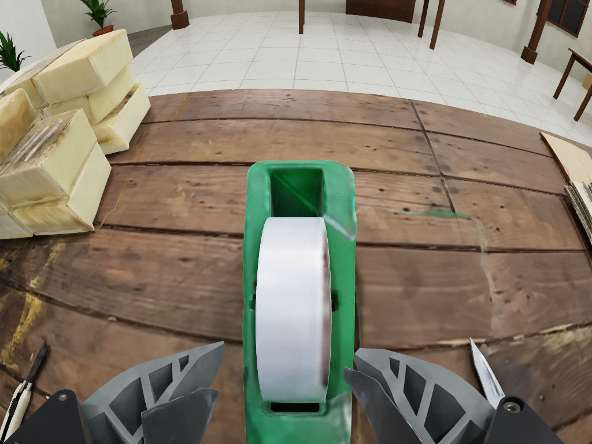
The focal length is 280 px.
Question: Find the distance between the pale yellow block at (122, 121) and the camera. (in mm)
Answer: 321mm

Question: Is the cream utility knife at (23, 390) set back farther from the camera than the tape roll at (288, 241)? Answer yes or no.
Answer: yes

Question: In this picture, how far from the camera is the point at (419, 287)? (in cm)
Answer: 22cm

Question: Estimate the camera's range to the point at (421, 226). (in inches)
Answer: 10in

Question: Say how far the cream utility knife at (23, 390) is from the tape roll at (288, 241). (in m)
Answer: 0.29m

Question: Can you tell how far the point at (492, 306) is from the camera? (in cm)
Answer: 21cm

